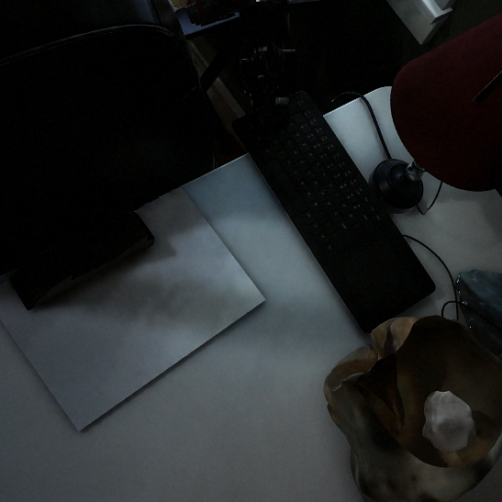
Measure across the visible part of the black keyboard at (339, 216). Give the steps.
Real size ≈ 37.2 cm
Edges: (266, 105), (402, 312)
Apparent size = √((402 - 266)² + (312 - 105)²) = 248 px
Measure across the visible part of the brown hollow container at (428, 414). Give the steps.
Real size ≈ 22.3 cm
Edges: (393, 318), (459, 497)
Apparent size = √((459 - 393)² + (497 - 318)²) = 191 px
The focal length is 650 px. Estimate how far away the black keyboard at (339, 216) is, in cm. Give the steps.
Distance = focal length · real size / apparent size = 650 · 37.2 / 248 = 97.5 cm
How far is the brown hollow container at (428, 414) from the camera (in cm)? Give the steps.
Distance = focal length · real size / apparent size = 650 · 22.3 / 191 = 75.9 cm
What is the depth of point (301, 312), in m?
0.90
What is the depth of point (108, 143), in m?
0.76
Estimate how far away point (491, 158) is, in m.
0.78
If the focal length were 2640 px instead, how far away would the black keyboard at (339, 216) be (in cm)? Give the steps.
Distance = focal length · real size / apparent size = 2640 · 37.2 / 248 = 396.0 cm
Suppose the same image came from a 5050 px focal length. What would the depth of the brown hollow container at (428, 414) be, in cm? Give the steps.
Distance = focal length · real size / apparent size = 5050 · 22.3 / 191 = 589.6 cm
